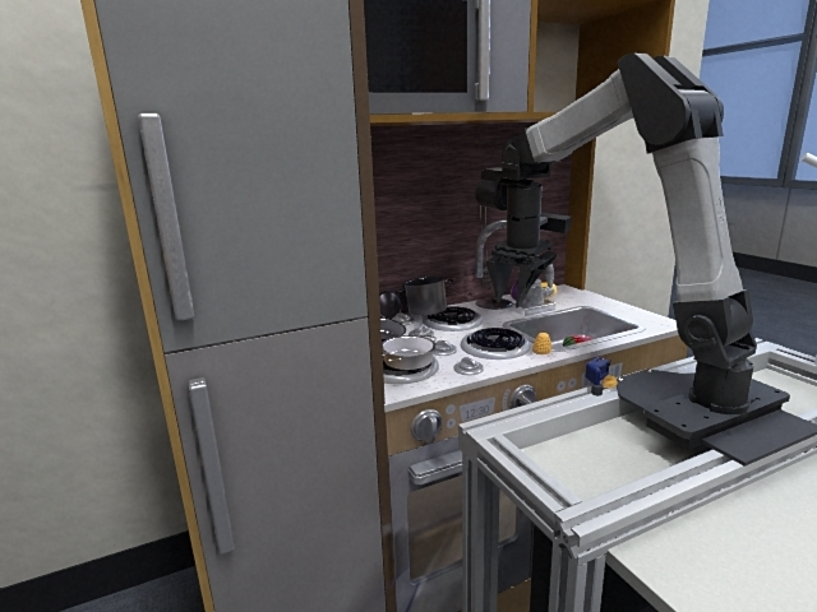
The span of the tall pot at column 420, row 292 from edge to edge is 8.3 centimetres.
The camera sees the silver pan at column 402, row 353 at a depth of 91.5 centimetres.
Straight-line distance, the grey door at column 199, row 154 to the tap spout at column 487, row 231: 68.3 centimetres.
